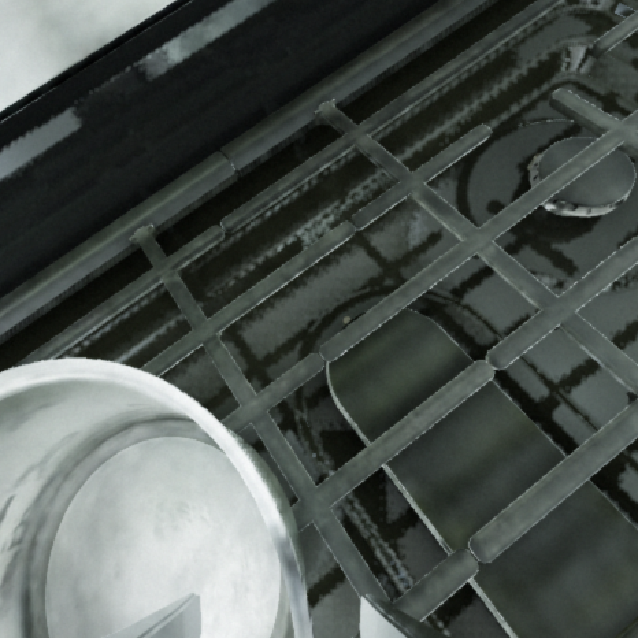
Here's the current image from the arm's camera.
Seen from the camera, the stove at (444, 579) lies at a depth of 16 cm.
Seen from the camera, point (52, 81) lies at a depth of 15 cm.
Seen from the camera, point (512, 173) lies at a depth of 28 cm.
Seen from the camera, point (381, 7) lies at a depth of 26 cm.
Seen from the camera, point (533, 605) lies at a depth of 18 cm.
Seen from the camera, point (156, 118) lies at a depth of 21 cm.
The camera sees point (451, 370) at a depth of 21 cm.
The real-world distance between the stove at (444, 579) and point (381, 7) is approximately 34 cm.
